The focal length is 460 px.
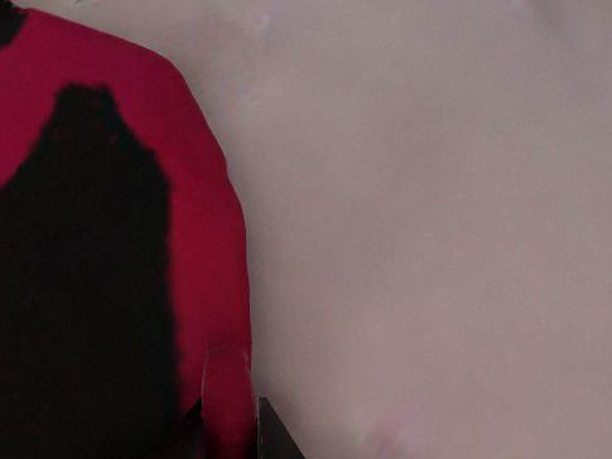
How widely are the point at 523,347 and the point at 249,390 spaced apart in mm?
88

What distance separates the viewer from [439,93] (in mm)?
173

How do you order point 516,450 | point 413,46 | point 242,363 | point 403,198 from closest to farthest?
point 242,363, point 516,450, point 403,198, point 413,46

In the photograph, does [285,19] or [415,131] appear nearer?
[415,131]

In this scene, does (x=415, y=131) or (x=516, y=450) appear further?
(x=415, y=131)

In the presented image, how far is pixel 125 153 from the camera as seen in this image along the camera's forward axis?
0.116 m

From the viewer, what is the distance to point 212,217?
109 mm

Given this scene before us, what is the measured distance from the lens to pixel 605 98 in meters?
0.189

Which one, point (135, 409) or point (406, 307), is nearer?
point (135, 409)

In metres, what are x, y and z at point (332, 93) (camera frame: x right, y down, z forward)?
(0.010, -0.050, 0.166)

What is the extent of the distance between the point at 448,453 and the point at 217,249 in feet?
0.267

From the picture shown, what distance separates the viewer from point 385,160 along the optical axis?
153 mm

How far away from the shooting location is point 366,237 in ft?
0.455

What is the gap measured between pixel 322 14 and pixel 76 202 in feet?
0.458

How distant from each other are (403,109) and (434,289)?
0.231ft

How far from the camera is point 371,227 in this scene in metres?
0.140

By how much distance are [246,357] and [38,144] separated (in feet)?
0.288

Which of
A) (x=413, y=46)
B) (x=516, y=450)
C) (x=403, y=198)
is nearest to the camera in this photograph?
(x=516, y=450)

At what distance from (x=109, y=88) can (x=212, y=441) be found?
0.342 feet

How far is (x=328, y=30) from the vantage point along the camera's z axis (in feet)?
0.612

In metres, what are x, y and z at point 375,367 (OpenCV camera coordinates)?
(0.019, 0.037, 0.121)

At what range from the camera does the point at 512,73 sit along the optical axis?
0.186 metres

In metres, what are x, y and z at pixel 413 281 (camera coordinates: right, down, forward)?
(0.032, 0.015, 0.133)
